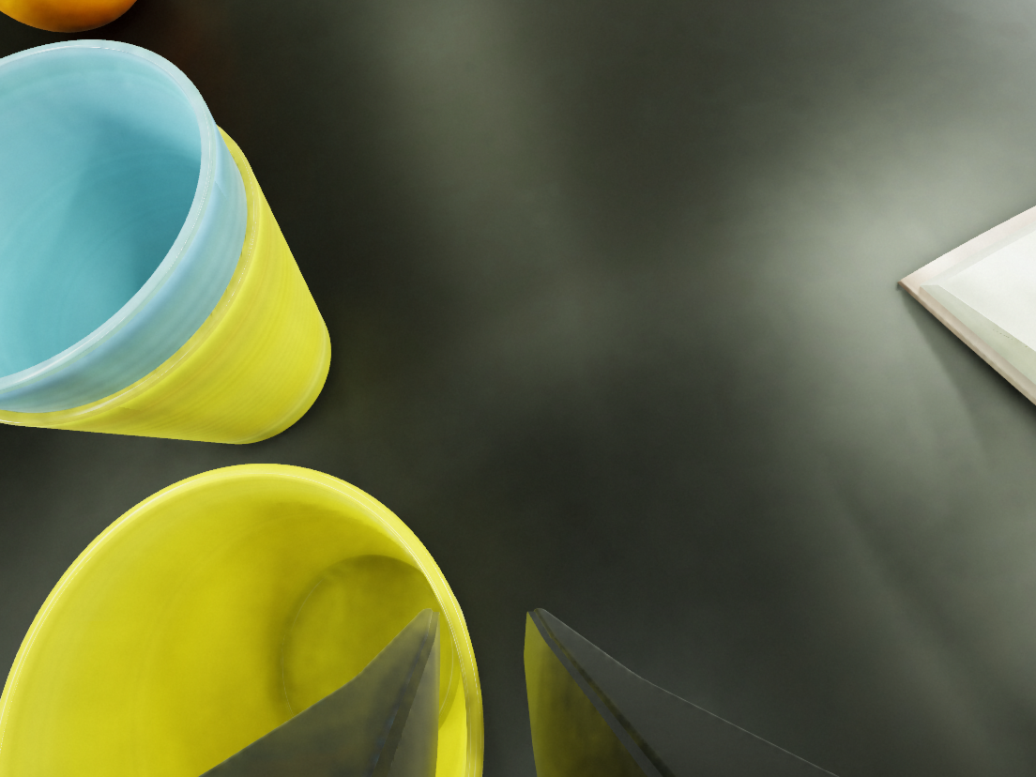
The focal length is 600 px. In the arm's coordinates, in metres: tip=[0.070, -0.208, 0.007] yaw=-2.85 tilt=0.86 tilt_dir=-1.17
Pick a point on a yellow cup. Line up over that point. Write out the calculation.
Yellow cup: at (210, 379)
Spot straight below the gripper: (509, 603)
Offset right in the image ~ -0.059 m
Offset up in the image ~ 0.047 m
Image right, in the arm's axes = (cos(yaw), sin(yaw)) = (cos(-2.85), sin(-2.85)) = (-0.958, -0.287)
Image up, in the arm's axes = (-sin(yaw), cos(yaw)) = (0.287, -0.958)
Move = offset right * image right + offset up * image up = -0.059 * (-0.958, -0.287) + 0.047 * (0.287, -0.958) = (0.070, -0.028) m
Target = tip + move = (0.070, -0.208) + (0.070, -0.028) = (0.140, -0.236) m
Length of the move = sqrt(0.070**2 + (-0.028)**2) = 0.075 m
Lined up to begin with (within 0.02 m)? 0.075 >= 0.02, so no
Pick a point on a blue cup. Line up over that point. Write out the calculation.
Blue cup: at (93, 279)
Spot straight below the gripper: (509, 603)
Offset right in the image ~ -0.111 m
Offset up in the image ~ 0.085 m
Image right, in the arm's axes = (cos(yaw), sin(yaw)) = (cos(-2.85), sin(-2.85)) = (-0.958, -0.287)
Image up, in the arm's axes = (-sin(yaw), cos(yaw)) = (0.287, -0.958)
Move = offset right * image right + offset up * image up = -0.111 * (-0.958, -0.287) + 0.085 * (0.287, -0.958) = (0.131, -0.050) m
Target = tip + move = (0.070, -0.208) + (0.131, -0.050) = (0.201, -0.258) m
Length of the move = sqrt(0.131**2 + (-0.050)**2) = 0.140 m
Lined up to begin with (within 0.02 m)? 0.140 >= 0.02, so no
